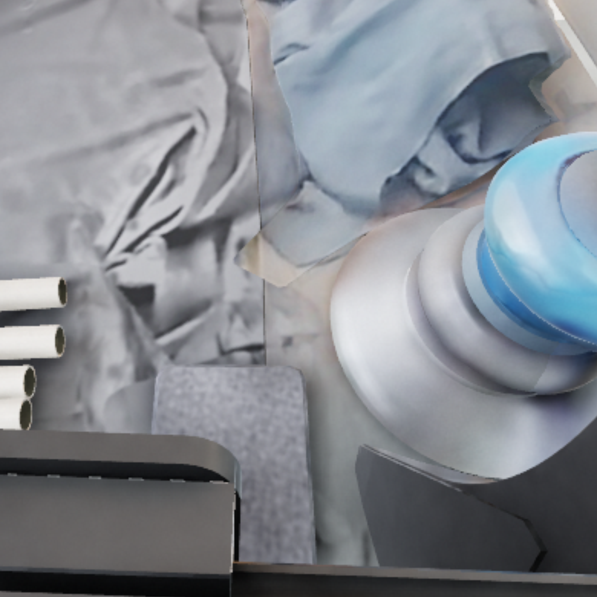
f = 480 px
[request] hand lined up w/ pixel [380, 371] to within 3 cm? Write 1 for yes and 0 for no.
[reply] 0
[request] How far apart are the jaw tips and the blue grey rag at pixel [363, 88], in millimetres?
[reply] The blue grey rag at pixel [363, 88] is 185 mm away.
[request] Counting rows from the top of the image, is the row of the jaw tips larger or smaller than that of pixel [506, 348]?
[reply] The row number is larger for the jaw tips.
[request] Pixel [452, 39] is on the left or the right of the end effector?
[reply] From what I can see, right.
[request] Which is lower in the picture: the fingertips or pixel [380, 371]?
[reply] The fingertips are lower in the picture.
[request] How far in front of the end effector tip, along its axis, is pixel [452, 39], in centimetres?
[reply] 15.4 cm forward.
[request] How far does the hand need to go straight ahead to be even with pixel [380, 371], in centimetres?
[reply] Pixel [380, 371] is 3.7 cm ahead.
